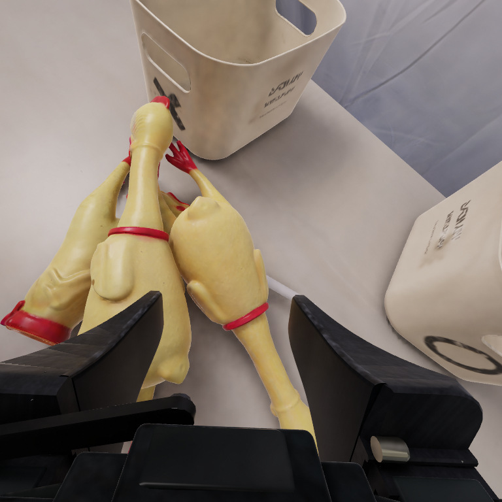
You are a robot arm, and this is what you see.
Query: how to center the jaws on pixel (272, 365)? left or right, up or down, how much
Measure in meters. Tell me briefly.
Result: Move 0.040 m to the right and 0.107 m down.
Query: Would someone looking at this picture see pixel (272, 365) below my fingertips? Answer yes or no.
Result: Yes.
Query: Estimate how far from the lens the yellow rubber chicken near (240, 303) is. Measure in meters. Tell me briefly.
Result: Close to 0.223 m.
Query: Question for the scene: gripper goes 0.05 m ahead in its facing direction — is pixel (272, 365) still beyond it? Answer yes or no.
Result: yes
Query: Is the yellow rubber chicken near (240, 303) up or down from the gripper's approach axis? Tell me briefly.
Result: You'd move down.
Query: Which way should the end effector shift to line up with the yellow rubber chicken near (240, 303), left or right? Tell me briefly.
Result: My answer: right.
